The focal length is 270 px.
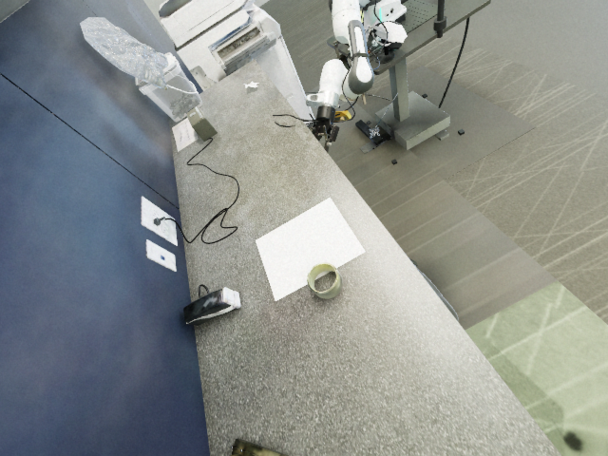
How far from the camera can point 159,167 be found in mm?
1141

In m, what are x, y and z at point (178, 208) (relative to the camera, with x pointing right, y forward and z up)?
(-0.522, 1.103, 0.081)

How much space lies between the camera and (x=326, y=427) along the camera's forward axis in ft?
1.807

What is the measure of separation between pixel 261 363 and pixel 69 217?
0.559 m

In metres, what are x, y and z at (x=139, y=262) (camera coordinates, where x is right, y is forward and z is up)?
(-0.448, 0.726, -0.094)

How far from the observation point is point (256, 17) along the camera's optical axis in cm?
177.4

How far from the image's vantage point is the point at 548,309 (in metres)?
1.190

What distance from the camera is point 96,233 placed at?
2.123ft

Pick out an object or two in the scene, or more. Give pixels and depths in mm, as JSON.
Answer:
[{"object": "tape roll", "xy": [336, 289], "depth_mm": 661}, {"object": "white paper sign", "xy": [188, 135], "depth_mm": 1404}, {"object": "white flat paper sheet", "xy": [301, 235], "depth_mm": 817}, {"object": "clear plastic bag", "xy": [143, 55], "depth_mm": 1248}, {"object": "clear plastic bucket", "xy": [181, 101], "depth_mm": 1465}]

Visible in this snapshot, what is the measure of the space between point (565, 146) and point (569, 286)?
2.845 feet

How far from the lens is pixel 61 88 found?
32.34 inches

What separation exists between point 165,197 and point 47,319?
2.205 ft

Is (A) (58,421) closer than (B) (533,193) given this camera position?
Yes

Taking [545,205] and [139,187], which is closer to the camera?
[139,187]

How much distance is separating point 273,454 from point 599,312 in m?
1.454

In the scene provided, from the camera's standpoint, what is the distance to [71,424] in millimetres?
409

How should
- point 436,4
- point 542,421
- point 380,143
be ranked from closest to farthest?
1. point 542,421
2. point 436,4
3. point 380,143

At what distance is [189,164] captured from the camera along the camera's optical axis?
4.097ft
